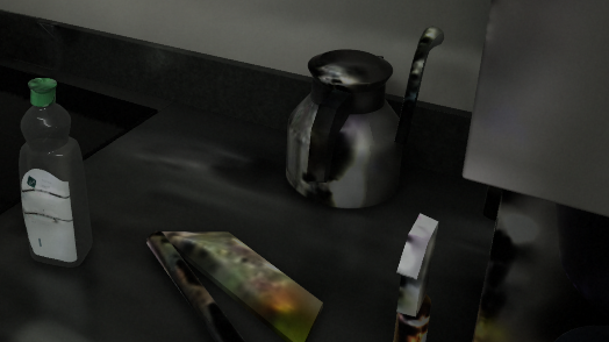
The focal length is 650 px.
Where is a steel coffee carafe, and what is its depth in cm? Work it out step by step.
Pixel: (348, 82)
Endpoints: (342, 208), (348, 48)
Size in pixels = sqrt((348 - 342)^2 + (208 - 48)^2) = 160 px
Real size ≈ 21.7 cm
Distance from the camera = focal length * real size / size in pixels = 650 * 21.7 / 160 = 88.2 cm
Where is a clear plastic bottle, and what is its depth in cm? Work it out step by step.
Pixel: (65, 226)
Endpoints: (21, 190), (85, 182)
Size in pixels = sqrt((85 - 21)^2 + (190 - 182)^2) = 64 px
Real size ≈ 7.3 cm
Distance from the camera = focal length * real size / size in pixels = 650 * 7.3 / 64 = 74.1 cm
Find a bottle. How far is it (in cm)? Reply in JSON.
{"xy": [417, 318], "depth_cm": 57.0}
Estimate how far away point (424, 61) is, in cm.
79.2
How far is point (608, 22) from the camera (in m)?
0.248
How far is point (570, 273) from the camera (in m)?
0.362
